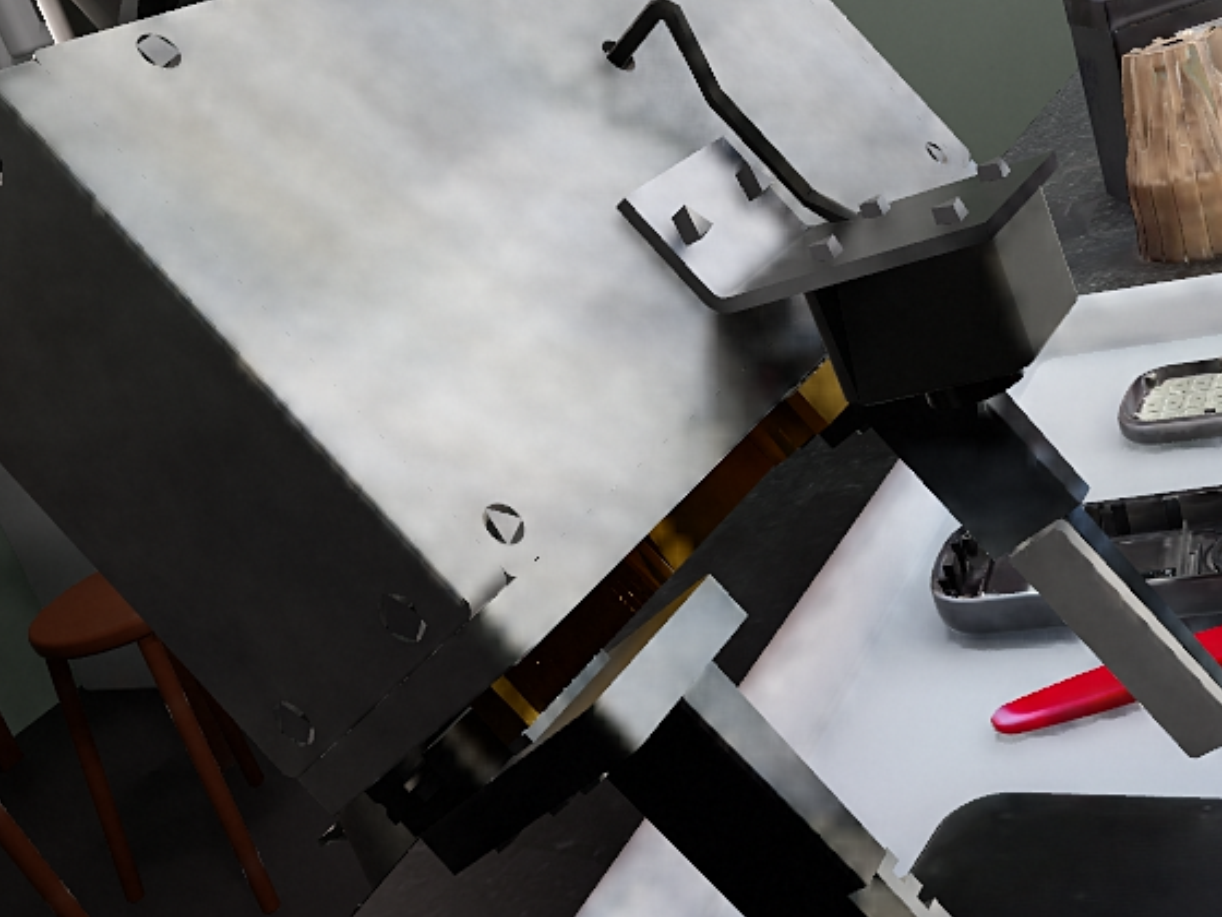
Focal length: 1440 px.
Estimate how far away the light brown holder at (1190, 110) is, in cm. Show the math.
Physical size ≈ 8.3 cm
Opposite edges: (1171, 39), (1217, 257)
Size in pixels = √((1217 - 1171)² + (257 - 39)²) = 223 px
Distance from the camera = focal length × physical size / size in pixels = 1440 × 8.3 / 223 = 53.6 cm
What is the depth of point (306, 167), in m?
0.149
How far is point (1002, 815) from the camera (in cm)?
23.9
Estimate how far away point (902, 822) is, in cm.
29.2
